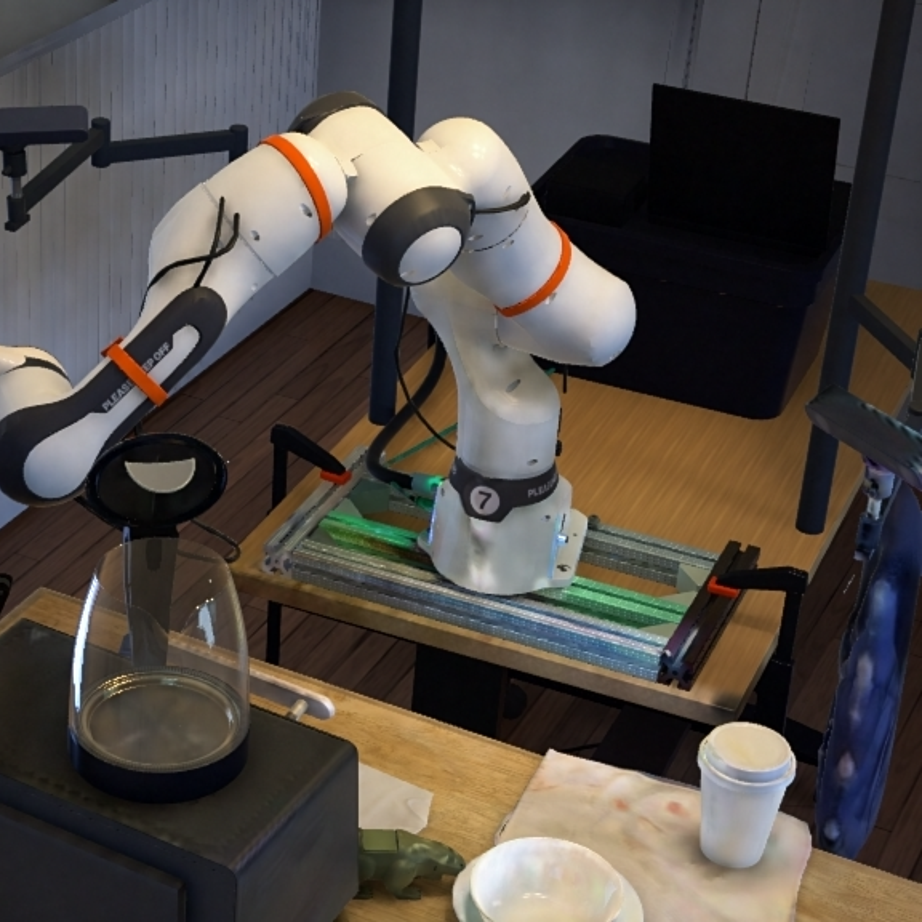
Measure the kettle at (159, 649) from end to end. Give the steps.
Real size ~ 30.7 cm
Edges: (159, 432), (159, 803)
Size in the image = 803 - 432 = 371 px
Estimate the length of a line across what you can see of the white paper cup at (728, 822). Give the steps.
Real size ~ 6.5 cm
Edges: (701, 817), (771, 830)
Size in the image = sqrt((771 - 701)**2 + (830 - 817)**2) = 71 px
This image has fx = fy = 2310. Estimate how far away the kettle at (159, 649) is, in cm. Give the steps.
Depth = focal length * real size / size in the image = 2310 * 30.7 / 371 = 191.2 cm
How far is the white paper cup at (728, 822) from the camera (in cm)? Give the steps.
Depth = focal length * real size / size in the image = 2310 * 6.5 / 71 = 211.5 cm
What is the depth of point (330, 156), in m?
2.126
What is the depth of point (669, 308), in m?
3.028
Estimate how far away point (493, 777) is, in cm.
229.0
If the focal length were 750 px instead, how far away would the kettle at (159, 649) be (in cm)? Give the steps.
Depth = focal length * real size / size in the image = 750 * 30.7 / 371 = 62.1 cm
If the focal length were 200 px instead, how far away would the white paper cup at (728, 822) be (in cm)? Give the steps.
Depth = focal length * real size / size in the image = 200 * 6.5 / 71 = 18.3 cm
